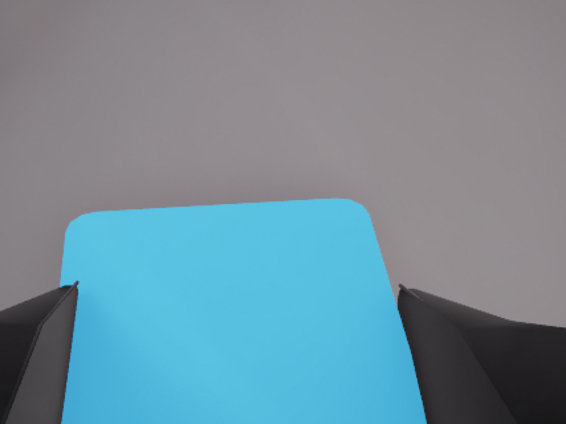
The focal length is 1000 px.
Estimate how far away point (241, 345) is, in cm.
13.4
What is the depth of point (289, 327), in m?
0.136
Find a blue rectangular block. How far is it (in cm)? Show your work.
Pixel: (227, 392)
Opposite edges: (70, 360), (406, 341)
Span in the image = √((406 − 70)² + (360 − 341)²) = 337 px
Actual span ≈ 4.5 cm
Depth = focal length × actual span ÷ span in the image = 1000 × 4.5 ÷ 337 = 13.4 cm
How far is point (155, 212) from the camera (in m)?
0.158
